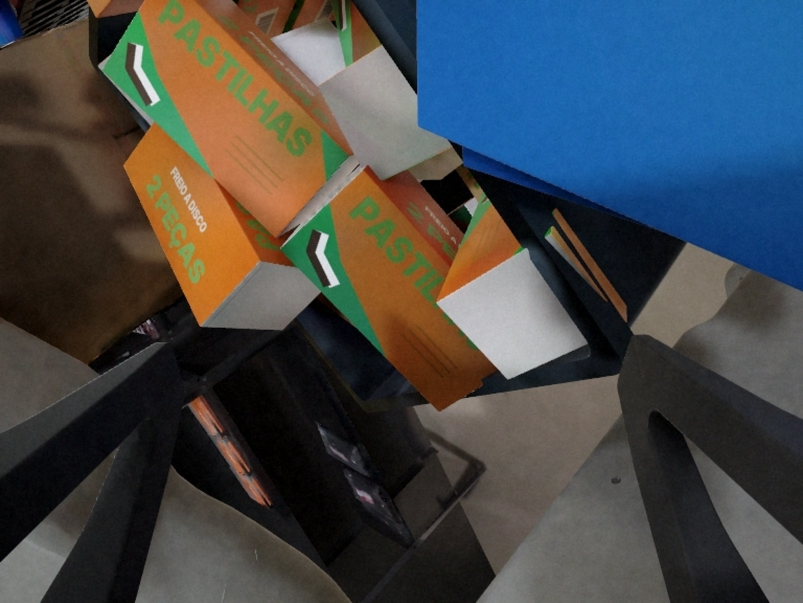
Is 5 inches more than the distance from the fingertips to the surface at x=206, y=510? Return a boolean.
False
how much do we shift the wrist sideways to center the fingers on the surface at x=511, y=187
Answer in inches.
1.4 to the right
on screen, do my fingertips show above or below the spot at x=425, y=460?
Above
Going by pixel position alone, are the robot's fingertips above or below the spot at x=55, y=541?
Above
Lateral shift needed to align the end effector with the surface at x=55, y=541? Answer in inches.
5.1 to the left
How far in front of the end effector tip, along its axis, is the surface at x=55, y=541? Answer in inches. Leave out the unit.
1.5
